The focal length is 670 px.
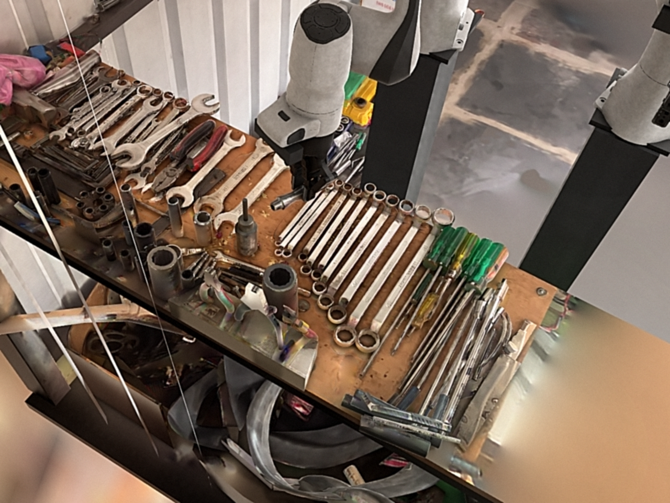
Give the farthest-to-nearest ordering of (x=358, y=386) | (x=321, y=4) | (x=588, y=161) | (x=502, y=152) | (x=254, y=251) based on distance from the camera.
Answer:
(x=502, y=152) → (x=588, y=161) → (x=254, y=251) → (x=358, y=386) → (x=321, y=4)

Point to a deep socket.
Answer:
(204, 220)

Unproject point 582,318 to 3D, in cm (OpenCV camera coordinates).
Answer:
(41.9, 11.4, 112.9)

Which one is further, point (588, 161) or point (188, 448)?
point (188, 448)

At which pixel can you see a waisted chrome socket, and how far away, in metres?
(287, 199), 1.146 metres

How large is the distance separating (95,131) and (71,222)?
0.676ft

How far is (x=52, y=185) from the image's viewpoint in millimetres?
1142

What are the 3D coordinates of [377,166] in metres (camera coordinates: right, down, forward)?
(0.117, -0.232, 1.832)

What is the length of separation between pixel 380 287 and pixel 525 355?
0.258 metres

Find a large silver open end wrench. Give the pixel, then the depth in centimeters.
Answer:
(145, 145), 125.0 centimeters

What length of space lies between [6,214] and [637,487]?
3.619 feet

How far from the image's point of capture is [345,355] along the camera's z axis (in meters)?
1.054

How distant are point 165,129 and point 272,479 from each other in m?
0.811

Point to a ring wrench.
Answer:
[338, 239]

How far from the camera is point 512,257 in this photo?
2538mm

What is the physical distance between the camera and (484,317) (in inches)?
43.91

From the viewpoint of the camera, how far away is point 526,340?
1.085 m

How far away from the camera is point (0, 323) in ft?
5.385

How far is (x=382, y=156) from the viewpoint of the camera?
1.792m

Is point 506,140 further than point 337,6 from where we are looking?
Yes

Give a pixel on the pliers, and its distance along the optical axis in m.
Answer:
(194, 164), 1.233 m

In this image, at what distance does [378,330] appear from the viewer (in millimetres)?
1065
